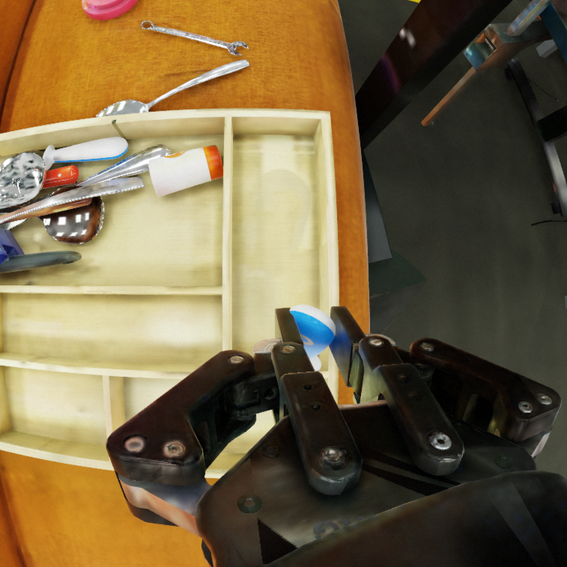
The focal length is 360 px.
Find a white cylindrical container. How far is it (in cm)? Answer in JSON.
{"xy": [195, 172], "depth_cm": 28.2}
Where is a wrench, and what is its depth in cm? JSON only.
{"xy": [205, 40], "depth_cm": 43.3}
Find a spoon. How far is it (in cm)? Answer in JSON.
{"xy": [24, 184], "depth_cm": 29.1}
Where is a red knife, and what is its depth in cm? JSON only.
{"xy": [68, 172], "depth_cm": 29.3}
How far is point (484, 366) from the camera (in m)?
0.101
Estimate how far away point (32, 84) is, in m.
0.432
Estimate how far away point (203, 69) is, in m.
0.436
